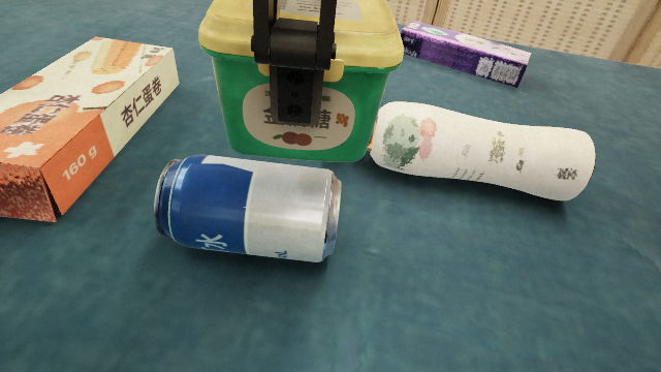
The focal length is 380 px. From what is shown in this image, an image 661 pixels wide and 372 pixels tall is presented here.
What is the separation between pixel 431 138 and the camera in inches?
12.39

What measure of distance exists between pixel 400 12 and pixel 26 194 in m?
1.129

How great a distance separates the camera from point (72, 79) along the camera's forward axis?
0.346 meters

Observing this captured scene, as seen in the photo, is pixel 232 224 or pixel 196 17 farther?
pixel 196 17

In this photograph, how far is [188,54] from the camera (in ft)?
1.673

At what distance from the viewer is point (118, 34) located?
534 millimetres

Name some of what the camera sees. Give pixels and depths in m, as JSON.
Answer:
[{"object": "white bottle", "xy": [532, 164], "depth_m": 0.315}, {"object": "purple box", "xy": [476, 53], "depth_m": 0.533}]

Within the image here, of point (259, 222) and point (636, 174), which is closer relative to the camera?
point (259, 222)

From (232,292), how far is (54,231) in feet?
0.461

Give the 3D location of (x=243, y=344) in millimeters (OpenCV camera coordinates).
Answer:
(-52, 94, 223)

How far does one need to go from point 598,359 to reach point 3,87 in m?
0.586

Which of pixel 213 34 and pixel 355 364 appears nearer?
pixel 213 34

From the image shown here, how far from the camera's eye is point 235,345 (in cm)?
22.2

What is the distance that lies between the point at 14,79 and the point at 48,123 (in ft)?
0.643

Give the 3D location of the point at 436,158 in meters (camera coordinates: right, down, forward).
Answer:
(0.090, -0.023, 0.320)

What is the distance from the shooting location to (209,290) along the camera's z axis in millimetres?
247

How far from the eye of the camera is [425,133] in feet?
1.033

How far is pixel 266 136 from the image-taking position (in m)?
0.187
